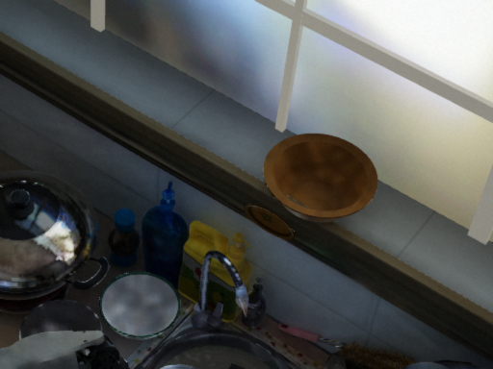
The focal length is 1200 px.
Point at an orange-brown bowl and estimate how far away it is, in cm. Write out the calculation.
Location: (339, 167)
Endpoints: (263, 177), (377, 177)
Size in the image = 377 - 263 = 114 px
Physical size ≈ 24.2 cm
Distance from the camera = focal length * physical size / size in the image = 1200 * 24.2 / 114 = 254.7 cm
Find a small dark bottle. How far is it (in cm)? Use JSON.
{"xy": [257, 303], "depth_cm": 276.2}
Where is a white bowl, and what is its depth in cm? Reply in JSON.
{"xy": [138, 312], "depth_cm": 280.9}
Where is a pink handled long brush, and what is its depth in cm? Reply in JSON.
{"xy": [372, 357], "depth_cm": 263.1}
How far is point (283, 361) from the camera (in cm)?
276.3
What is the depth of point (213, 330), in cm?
280.5
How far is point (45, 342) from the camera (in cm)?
227.6
